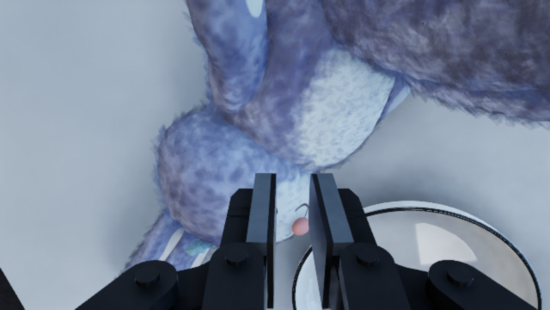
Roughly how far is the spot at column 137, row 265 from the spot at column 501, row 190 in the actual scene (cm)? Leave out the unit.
28

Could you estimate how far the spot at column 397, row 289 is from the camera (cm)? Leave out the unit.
8

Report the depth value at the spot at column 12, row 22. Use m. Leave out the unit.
0.32

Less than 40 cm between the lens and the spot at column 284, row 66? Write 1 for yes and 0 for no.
1

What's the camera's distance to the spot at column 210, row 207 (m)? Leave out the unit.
0.21

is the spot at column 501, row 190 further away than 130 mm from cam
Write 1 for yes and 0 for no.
1

